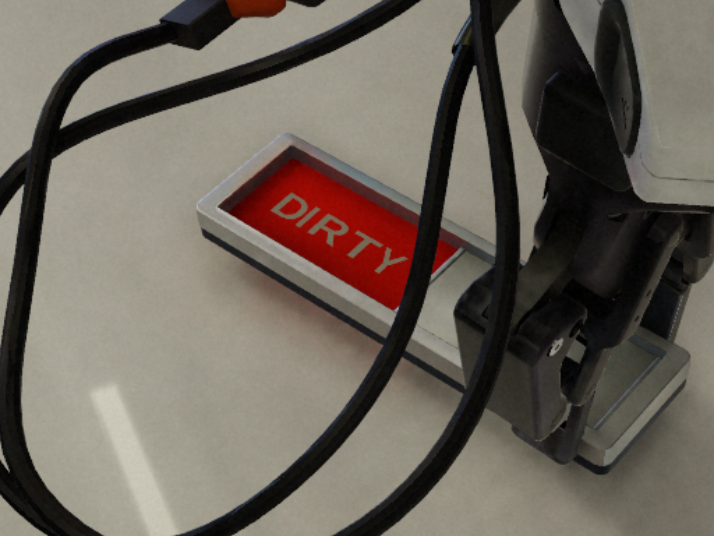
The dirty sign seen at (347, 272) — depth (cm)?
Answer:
It's 55.8 centimeters away.
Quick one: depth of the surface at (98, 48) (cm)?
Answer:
The surface at (98, 48) sits about 36.6 centimeters away.
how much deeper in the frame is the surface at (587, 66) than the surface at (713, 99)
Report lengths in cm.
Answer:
6.6 centimeters.
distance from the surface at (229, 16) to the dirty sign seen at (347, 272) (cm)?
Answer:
18.8 centimeters or so.
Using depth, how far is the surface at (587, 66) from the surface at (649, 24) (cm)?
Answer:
Estimated: 5.9 centimeters.
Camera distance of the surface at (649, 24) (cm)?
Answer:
The camera is 32.3 centimeters from the surface at (649, 24).
